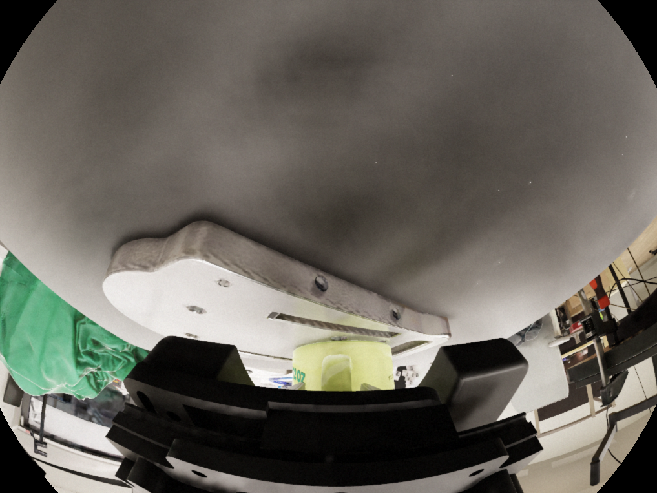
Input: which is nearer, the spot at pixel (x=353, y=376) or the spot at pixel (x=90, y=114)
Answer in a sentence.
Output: Between the spot at pixel (x=353, y=376) and the spot at pixel (x=90, y=114), the one more in the foreground is the spot at pixel (x=90, y=114).
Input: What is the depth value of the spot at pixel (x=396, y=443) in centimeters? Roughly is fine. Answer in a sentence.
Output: The estimated depth of the spot at pixel (x=396, y=443) from the camera is 3 cm.
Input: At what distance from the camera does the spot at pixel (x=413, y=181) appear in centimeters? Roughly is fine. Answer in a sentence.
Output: The spot at pixel (x=413, y=181) appears at a camera distance of 9 cm.
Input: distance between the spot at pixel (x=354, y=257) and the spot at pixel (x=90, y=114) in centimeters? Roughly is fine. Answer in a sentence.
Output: The segment joining the spot at pixel (x=354, y=257) and the spot at pixel (x=90, y=114) has a length of 14 cm.
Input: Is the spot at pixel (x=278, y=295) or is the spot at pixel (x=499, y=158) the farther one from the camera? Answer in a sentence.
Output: Comparing the spot at pixel (x=499, y=158) and the spot at pixel (x=278, y=295), the more distant object is the spot at pixel (x=278, y=295).
